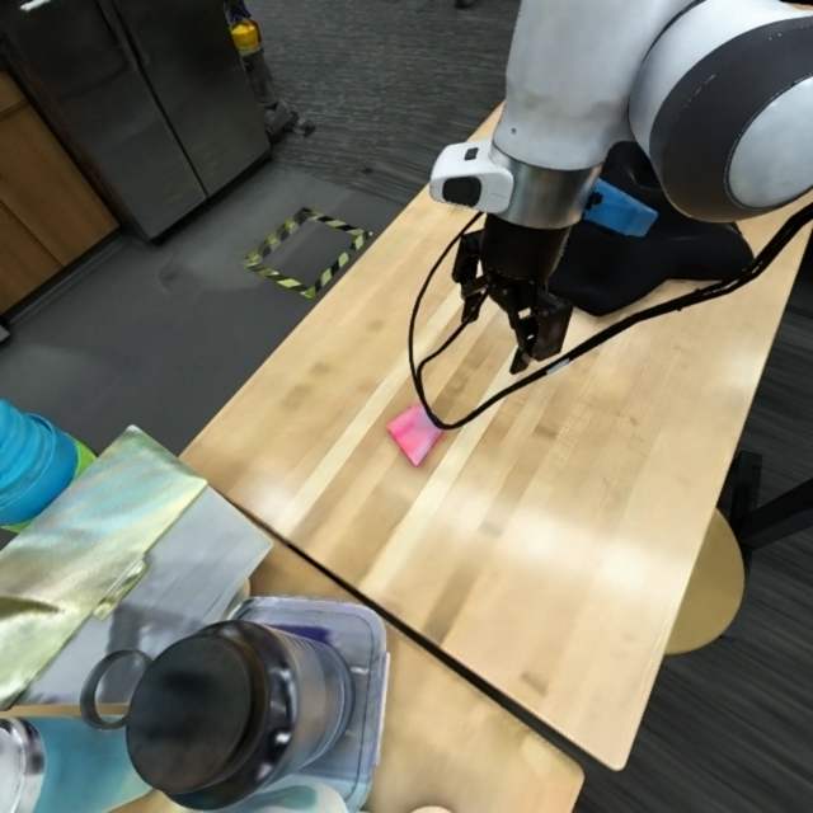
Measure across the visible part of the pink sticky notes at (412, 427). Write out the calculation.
Physical span ≈ 6.1 cm
Edge pixels: (402, 414), (430, 450)
Span in pixels = √((430 - 402)² + (450 - 414)²) = 46 px
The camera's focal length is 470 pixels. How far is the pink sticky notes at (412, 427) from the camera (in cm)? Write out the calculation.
Distance from the camera = focal length × physical span / span in pixels = 470 × 6.1 / 46 = 62.3 cm
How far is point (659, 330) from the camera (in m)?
0.644
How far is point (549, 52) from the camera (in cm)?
28.7
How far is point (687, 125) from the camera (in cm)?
25.2
